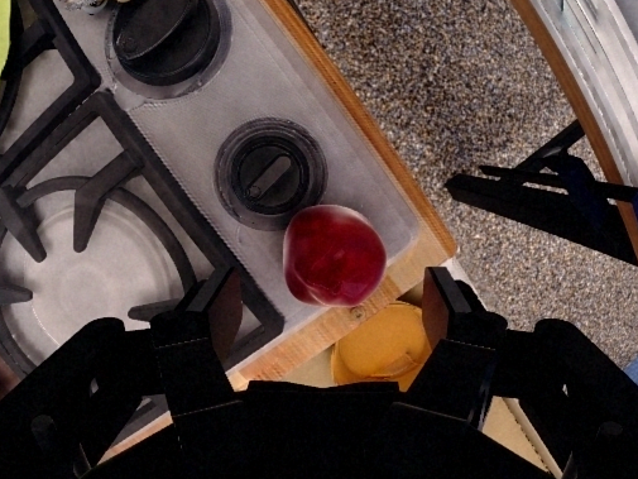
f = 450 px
Is the stove knob @ x=168, y=17 nearer the camera than the spot at pixel x=62, y=364, or is it the reverse?
the spot at pixel x=62, y=364

What depth does the camera see the spot at pixel x=469, y=236 at in millimeters?
~776 millimetres

Which is further off, the spot at pixel x=604, y=315 or the spot at pixel x=254, y=111?
the spot at pixel x=604, y=315

